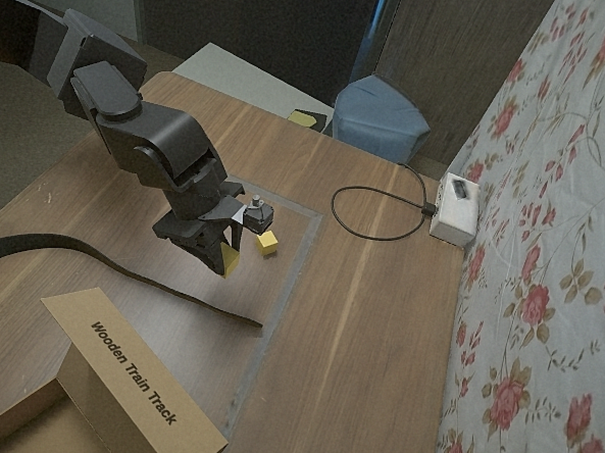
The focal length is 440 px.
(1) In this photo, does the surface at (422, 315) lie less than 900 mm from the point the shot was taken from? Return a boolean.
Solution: true
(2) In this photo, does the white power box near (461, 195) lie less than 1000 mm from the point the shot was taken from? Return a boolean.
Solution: true
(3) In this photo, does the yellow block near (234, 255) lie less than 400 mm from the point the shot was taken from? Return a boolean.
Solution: false
